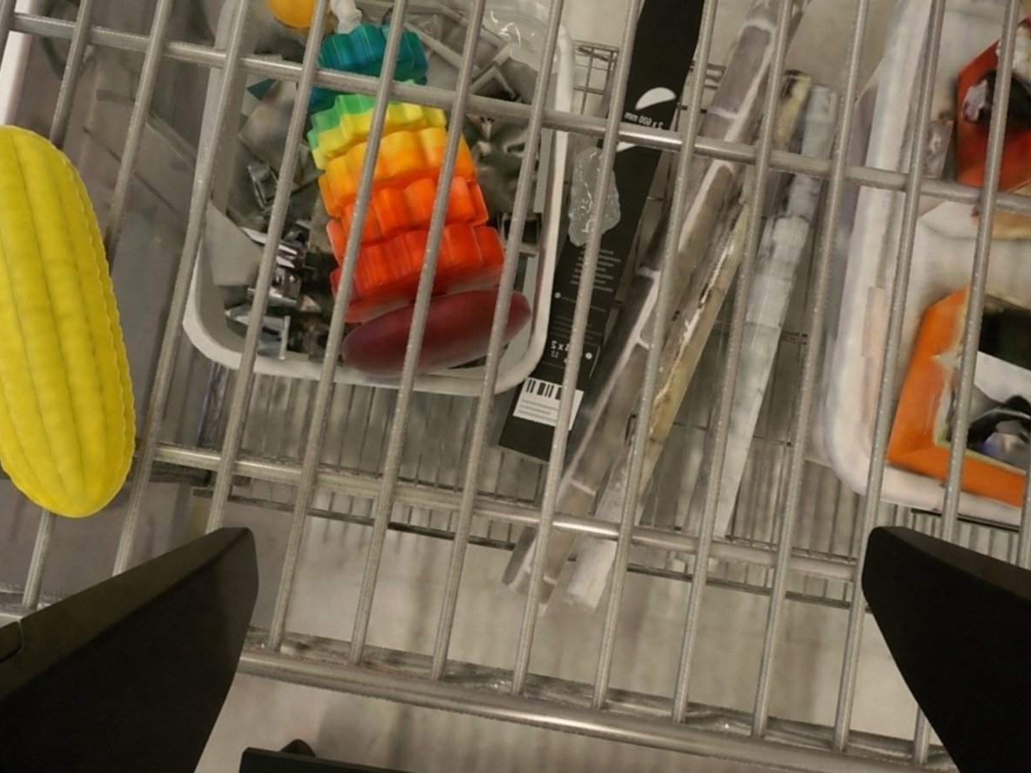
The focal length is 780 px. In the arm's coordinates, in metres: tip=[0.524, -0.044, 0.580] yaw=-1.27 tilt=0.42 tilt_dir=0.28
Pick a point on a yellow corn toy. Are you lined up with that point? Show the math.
Yellow corn toy: pixel (34, 386)
Where the gripper would land: (490, 496)
Gap right in the image ~ -0.107 m
Gap up in the image ~ 0.032 m
Image right, in the arm's axes = (cos(yaw), sin(yaw)) = (cos(-1.27), sin(-1.27)) = (0.296, -0.955)
Image up, in the arm's axes = (-sin(yaw), cos(yaw)) = (0.955, 0.296)
Move = gap right * image right + gap up * image up = -0.107 * (0.296, -0.955) + 0.032 * (0.955, 0.296) = (-0.001, 0.112) m
Target = tip + move = (0.524, -0.044) + (-0.001, 0.112) = (0.523, 0.068) m
Distance to move = sqrt((-0.001)**2 + 0.112**2) = 0.112 m
Lined up (within 0.02 m)? 0.112 >= 0.02, so no
